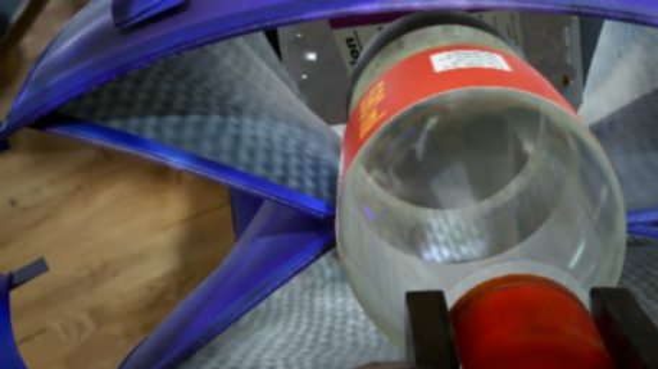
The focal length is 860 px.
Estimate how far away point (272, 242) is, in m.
0.339
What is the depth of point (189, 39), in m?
0.248
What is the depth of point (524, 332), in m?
0.141
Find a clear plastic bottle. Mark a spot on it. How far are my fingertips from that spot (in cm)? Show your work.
Where the fingertips would meet: pixel (511, 333), depth ~ 16.9 cm
Clear plastic bottle: pixel (422, 195), depth ~ 18.3 cm
Forward = object depth - fingertip depth = 18.3 - 16.9 = 1.4 cm
Right of the fingertips ~ -1.7 cm
Down from the fingertips ~ -2.7 cm
Total distance = sqrt(forward**2 + right**2 + down**2) = sqrt(1.4**2 + (-1.7)**2 + (-2.7)**2) = 3.5 cm
